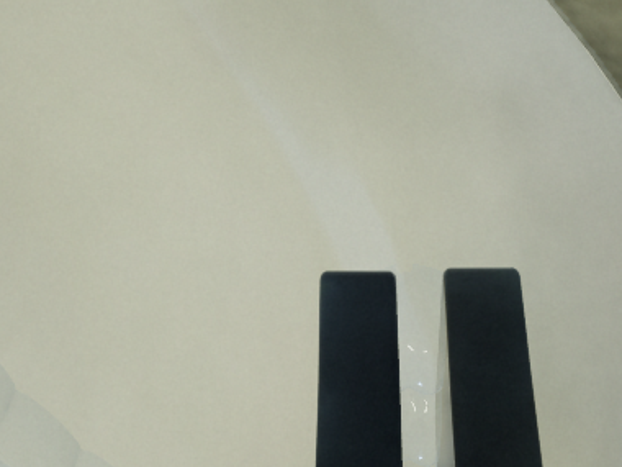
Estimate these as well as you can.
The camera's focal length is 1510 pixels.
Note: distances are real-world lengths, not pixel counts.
direct distance point 305,451–point 249,102: 8.6 cm.
which farther point 249,102 vs point 531,438: Point 249,102.
point 192,51 distance from lens: 27.3 cm.
proximity winner point 562,125 vs point 2,140: Point 562,125.
